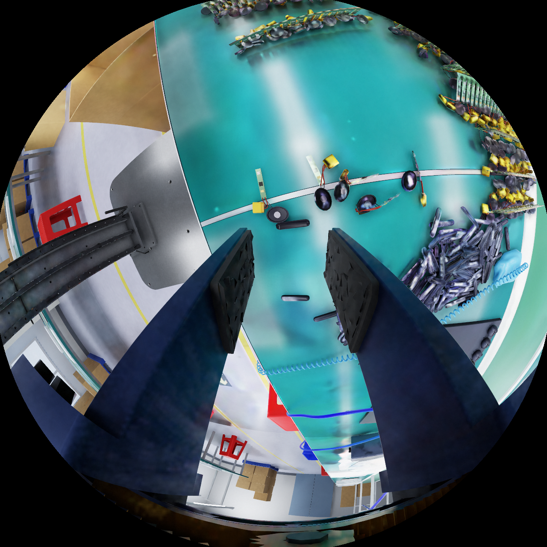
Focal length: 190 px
Input: How far into the scene is point column 101, row 231, counting from the camera, in millimetres?
Output: Approximately 442 mm.
Input: What is the depth value of point column 122, row 383, in millimetres?
Output: Approximately 17 mm.
Input: ok so point column 158, row 97 and the circuit strip seen at column 482, row 210, which one is further away from the camera in this shot
Output: Point column 158, row 97.
Input: Can you tell how far point column 286, row 416 is from the camera, in millimetres?
Output: Approximately 861 mm.
Input: Which is the more faraway one, point column 363, row 321 or point column 268, row 238?
Output: Point column 268, row 238.
Input: camera to point column 285, row 300 distance pls
Answer in millimetres.
Output: Approximately 189 mm.
Input: Now find how far point column 122, row 383 is from the circuit strip seen at column 482, row 210. Answer in millimetres.
Output: Approximately 255 mm.
Input: Estimate, in the real 3D scene, the distance from point column 101, row 231 to point column 286, row 416. Answer in millimetres.
Output: Approximately 1201 mm.
